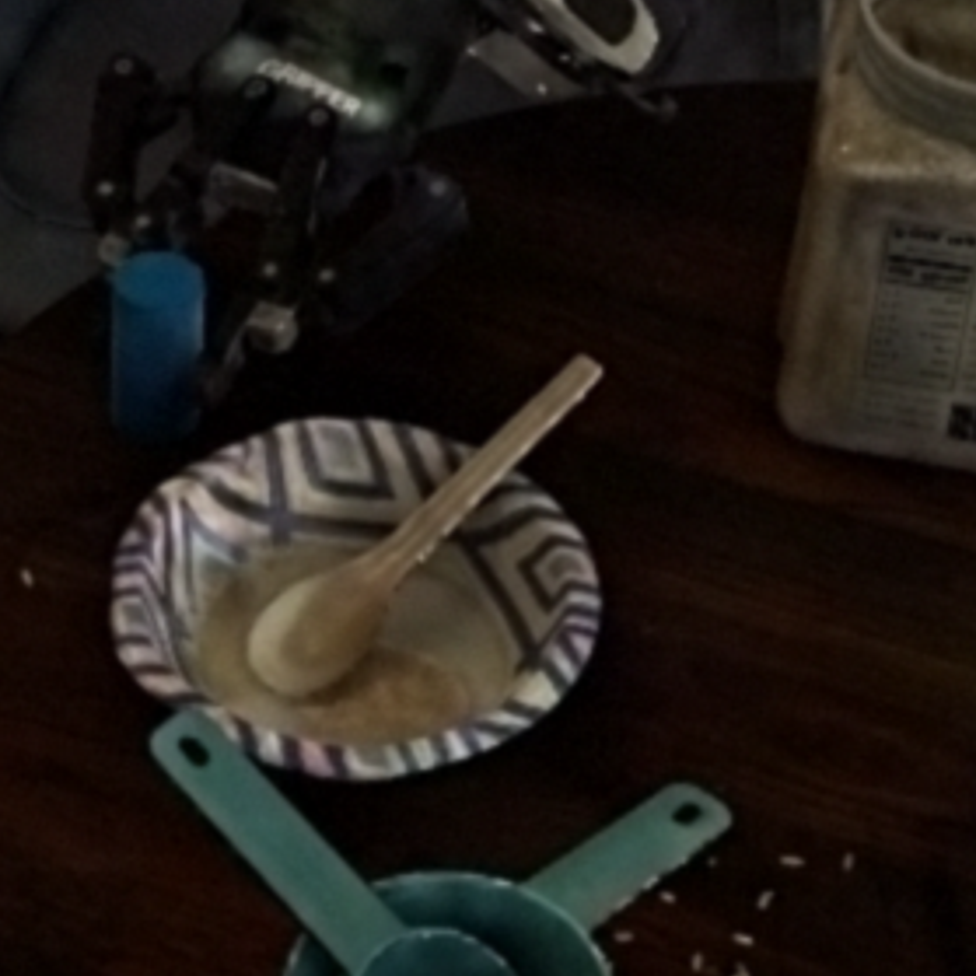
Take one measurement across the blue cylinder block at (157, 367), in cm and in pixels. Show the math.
True size ≈ 6.5 cm
Opposite edges: (157, 252), (157, 444)
Apparent size = 444 − 252 = 192 px
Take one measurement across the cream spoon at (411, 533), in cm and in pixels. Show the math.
True size ≈ 14.6 cm
Opposite edges: (262, 683), (587, 358)
Apparent size = √((587 − 262)² + (683 − 358)²) = 460 px
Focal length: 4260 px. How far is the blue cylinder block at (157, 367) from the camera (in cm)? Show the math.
Distance = focal length × true size ÷ apparent size = 4260 × 6.5 ÷ 192 = 144.2 cm
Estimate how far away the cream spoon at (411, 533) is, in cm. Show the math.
Distance = focal length × true size ÷ apparent size = 4260 × 14.6 ÷ 460 = 135.2 cm
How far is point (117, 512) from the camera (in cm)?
138.0
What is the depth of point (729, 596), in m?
1.349
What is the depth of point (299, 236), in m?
1.390
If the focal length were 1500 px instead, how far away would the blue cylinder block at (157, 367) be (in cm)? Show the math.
Distance = focal length × true size ÷ apparent size = 1500 × 6.5 ÷ 192 = 50.8 cm
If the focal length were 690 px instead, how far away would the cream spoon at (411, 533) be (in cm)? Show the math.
Distance = focal length × true size ÷ apparent size = 690 × 14.6 ÷ 460 = 21.9 cm
